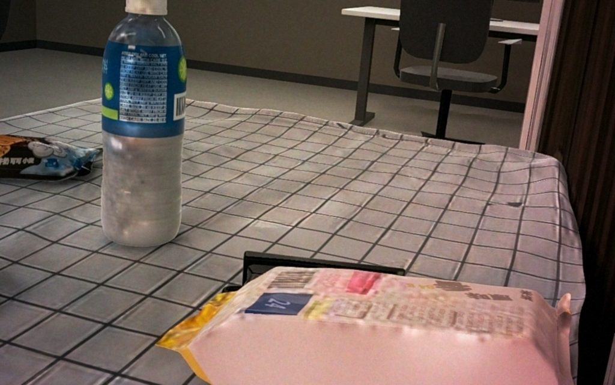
* **the clear plastic bottle @ (x=139, y=139) camera range:** 564 mm
* **pixel (x=37, y=112) behind pixel (x=293, y=381) (depth):** 620 mm
* **lens-to-pixel (x=33, y=284) distance:** 518 mm
* **pixel (x=591, y=203) depth estimate:** 813 mm
* **camera depth of pixel (x=173, y=43):** 561 mm
* **pixel (x=104, y=361) z distance from camera:** 428 mm
